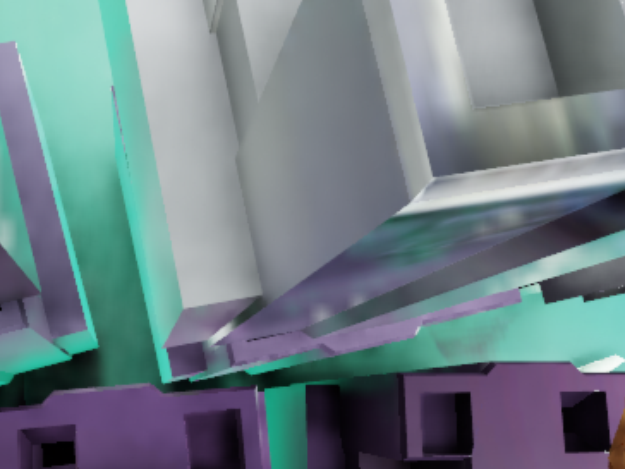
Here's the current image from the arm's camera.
Find the distance between pixel (95,43) and the camera. Say it as you would aloud.
Three hundred eleven millimetres
Am I right that pixel (14,19) is closer to the camera than pixel (169,445), or not? Reply YES or NO.
NO
which one is more distant pixel (35,36) or pixel (254,91)
Pixel (35,36)
Depth estimate for pixel (105,115), please. Say it as you would aloud.
Three hundred five millimetres
Is pixel (617,320) in excess of 200 millimetres from the lens? Reply YES or NO.
YES
How far are pixel (95,43) and pixel (169,445) from each other? Say it as you would aloud.
Two hundred fifteen millimetres
